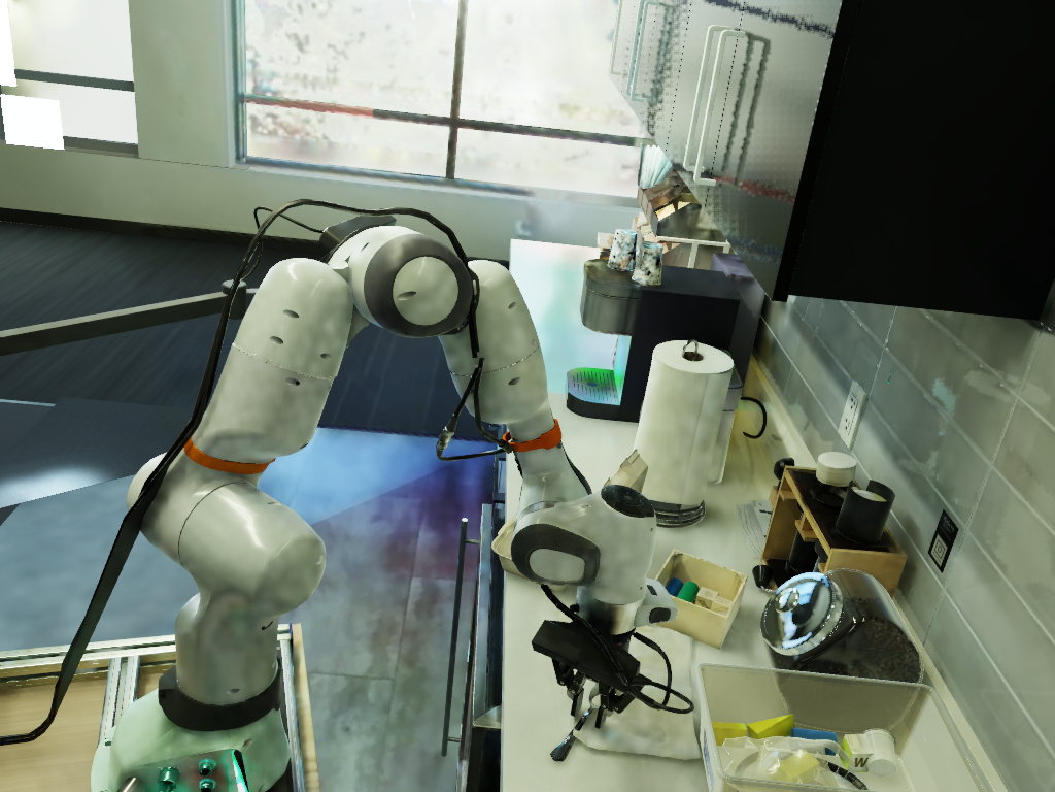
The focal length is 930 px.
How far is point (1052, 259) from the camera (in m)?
1.119
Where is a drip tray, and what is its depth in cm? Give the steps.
Pixel: (581, 396)
Edges: (564, 390), (618, 395)
Size in pixels = sqrt((618 - 564)**2 + (395 - 390)**2) = 54 px
True size ~ 12.7 cm
Distance = focal length * true size / size in pixels = 930 * 12.7 / 54 = 218.7 cm
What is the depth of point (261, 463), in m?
1.013
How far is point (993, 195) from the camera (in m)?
1.085
